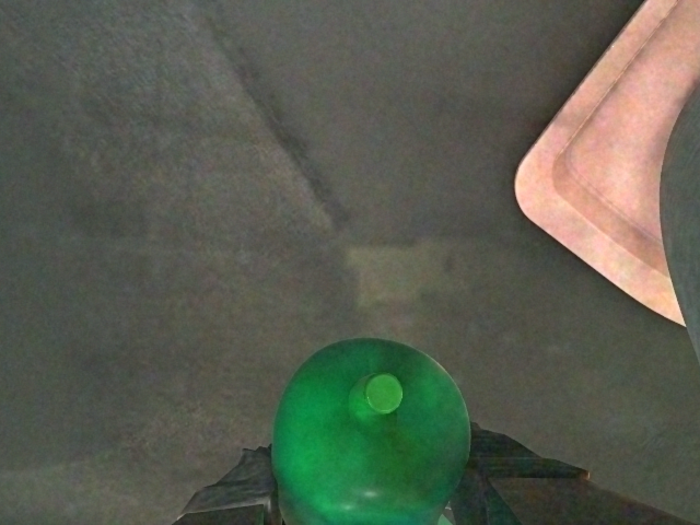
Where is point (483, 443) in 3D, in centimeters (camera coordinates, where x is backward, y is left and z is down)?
(-13.9, -2.0, 2.7)

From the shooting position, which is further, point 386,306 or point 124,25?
point 386,306

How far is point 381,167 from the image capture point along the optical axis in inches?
12.36

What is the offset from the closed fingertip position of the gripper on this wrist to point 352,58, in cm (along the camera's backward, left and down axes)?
(-13.9, 0.1, -9.8)

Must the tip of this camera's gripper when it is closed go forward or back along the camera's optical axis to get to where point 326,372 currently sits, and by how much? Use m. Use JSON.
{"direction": "back", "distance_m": 0.025}

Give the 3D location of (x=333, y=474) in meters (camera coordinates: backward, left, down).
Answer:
(-0.123, 0.002, 0.028)

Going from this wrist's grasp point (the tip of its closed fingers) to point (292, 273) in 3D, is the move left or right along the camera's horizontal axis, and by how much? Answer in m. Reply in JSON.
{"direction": "left", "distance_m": 0.023}

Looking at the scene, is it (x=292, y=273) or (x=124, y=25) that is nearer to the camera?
(x=124, y=25)

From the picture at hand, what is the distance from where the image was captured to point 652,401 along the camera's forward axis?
0.36 m

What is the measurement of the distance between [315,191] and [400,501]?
0.21m

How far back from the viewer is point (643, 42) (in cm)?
27.6

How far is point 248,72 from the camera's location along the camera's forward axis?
29.7 cm

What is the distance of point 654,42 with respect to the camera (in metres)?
0.29

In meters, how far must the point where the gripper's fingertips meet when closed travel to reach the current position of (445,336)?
0.20

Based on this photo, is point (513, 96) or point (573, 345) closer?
point (513, 96)

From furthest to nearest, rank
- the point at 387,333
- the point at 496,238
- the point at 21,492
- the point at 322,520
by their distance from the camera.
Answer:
the point at 21,492 → the point at 387,333 → the point at 496,238 → the point at 322,520

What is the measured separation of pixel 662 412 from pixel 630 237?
89mm

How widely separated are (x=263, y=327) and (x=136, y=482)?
0.10 meters

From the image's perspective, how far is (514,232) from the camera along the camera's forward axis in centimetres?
32.6

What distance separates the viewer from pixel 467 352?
0.35 meters

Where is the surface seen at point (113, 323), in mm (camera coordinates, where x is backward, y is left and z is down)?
(-352, 91, 23)

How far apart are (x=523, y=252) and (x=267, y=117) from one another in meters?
0.10

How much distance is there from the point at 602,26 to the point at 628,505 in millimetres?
210

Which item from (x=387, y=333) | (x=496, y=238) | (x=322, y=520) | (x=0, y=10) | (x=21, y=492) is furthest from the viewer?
(x=21, y=492)

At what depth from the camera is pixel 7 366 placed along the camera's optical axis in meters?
0.36

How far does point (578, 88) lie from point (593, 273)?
0.08 metres

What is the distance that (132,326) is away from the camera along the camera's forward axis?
0.35 m
